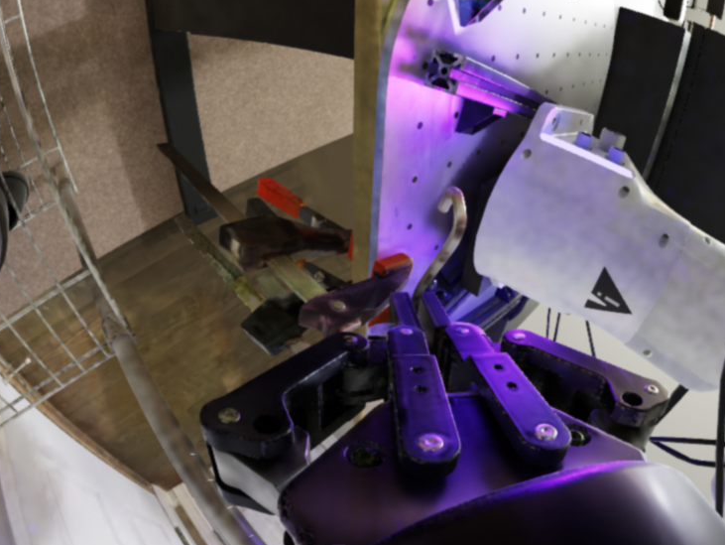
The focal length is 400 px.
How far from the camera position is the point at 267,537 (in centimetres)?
134.2

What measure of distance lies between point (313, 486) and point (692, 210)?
0.79 m

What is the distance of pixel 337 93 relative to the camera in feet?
3.52

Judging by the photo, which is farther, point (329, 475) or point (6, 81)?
point (6, 81)

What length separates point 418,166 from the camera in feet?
0.88

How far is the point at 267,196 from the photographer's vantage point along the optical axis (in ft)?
1.24

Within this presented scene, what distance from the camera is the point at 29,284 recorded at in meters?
0.70

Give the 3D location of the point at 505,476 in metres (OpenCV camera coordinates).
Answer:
(0.029, 0.041, 0.071)

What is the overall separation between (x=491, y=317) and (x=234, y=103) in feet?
2.50

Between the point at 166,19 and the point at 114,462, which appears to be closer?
the point at 166,19

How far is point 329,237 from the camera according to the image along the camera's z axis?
1.036ft

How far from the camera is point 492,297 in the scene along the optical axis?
0.54 meters

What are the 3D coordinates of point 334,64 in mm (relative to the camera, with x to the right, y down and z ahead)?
(-78, -576, 1007)

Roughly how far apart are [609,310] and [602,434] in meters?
0.20

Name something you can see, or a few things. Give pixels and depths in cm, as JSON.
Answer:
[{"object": "steel hook", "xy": [455, 196], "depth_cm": 11.2}, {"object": "wire rack", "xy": [214, 506], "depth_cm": 22.3}]

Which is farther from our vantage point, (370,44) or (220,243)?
(220,243)

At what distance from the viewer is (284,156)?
1.06 m

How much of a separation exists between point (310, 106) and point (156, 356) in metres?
0.86
